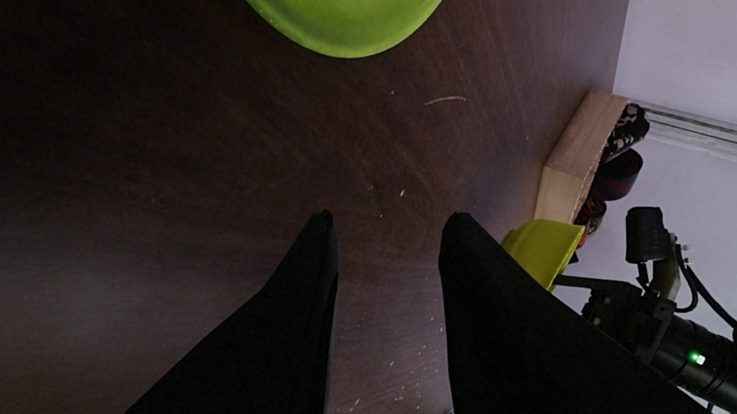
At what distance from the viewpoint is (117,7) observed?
0.096 m

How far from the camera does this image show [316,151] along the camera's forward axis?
17.5 cm

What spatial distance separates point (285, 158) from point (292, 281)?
0.320 feet

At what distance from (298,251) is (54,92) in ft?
0.217

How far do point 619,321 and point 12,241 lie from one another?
42.1 centimetres

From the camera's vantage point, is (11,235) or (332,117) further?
(332,117)

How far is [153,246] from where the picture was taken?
0.129m

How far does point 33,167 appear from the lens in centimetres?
9.5

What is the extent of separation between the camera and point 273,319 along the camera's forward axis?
61 mm

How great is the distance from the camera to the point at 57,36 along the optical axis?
3.49 inches

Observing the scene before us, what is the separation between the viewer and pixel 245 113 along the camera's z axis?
137 mm

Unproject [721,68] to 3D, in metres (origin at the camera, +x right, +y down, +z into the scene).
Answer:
(0.583, -0.230, 0.718)

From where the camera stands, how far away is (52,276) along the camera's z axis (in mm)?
108

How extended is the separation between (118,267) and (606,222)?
0.998 meters

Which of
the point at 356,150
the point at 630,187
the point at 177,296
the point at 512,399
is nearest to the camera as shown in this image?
the point at 512,399

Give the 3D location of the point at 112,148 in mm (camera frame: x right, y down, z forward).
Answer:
(-65, -15, 107)

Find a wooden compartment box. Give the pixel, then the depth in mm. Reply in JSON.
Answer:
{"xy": [561, 172], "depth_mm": 576}

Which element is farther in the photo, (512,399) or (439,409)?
(439,409)
